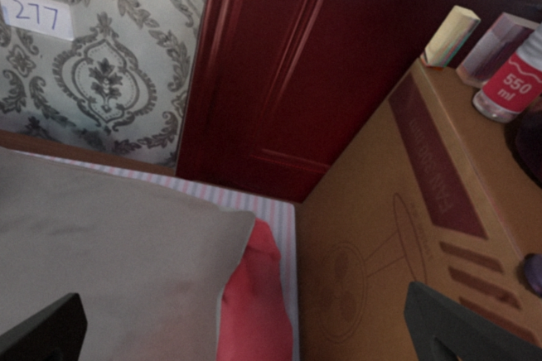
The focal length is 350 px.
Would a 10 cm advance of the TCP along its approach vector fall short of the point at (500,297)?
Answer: yes
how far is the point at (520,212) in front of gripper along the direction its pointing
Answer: That'd be 26.1 cm.
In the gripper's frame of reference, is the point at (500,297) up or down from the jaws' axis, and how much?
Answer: Move the gripper 18.9 cm down.
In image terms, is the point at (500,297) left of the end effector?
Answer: no
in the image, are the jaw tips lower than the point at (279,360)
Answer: No.
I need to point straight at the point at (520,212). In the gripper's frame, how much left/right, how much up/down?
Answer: Shift 31.9 cm right and 12.9 cm down.
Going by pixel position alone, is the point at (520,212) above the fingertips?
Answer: Yes.
